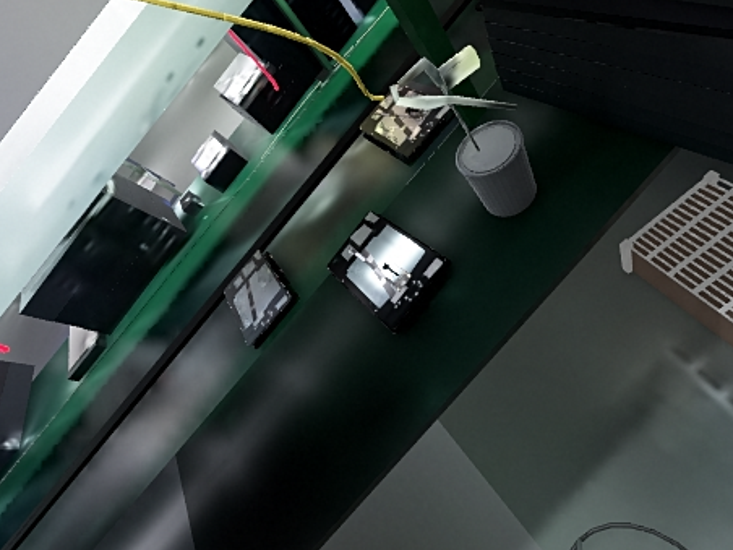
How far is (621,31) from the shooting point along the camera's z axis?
41.7 centimetres

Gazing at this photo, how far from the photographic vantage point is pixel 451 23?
0.967 metres

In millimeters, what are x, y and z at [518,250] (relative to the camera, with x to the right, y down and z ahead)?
(251, -40, 569)

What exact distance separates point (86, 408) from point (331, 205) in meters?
1.091

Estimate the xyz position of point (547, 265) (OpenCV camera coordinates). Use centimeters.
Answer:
(28.1, -1.5, 53.1)

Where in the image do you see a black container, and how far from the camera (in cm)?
(581, 107), 58.1 cm

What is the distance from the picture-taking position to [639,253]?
949 millimetres

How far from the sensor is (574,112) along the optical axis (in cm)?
60.4

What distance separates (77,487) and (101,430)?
0.162 metres

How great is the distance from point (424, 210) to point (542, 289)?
11.53 inches

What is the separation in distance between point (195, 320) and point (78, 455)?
0.585 metres

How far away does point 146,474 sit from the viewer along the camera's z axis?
95.5cm

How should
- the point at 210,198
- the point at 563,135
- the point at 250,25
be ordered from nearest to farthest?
the point at 250,25 < the point at 563,135 < the point at 210,198

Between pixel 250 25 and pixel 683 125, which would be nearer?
pixel 250 25

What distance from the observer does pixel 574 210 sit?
0.538 meters

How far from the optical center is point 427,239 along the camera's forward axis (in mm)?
689

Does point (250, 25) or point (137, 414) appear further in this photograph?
point (137, 414)

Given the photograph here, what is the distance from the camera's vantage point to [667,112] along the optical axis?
450mm
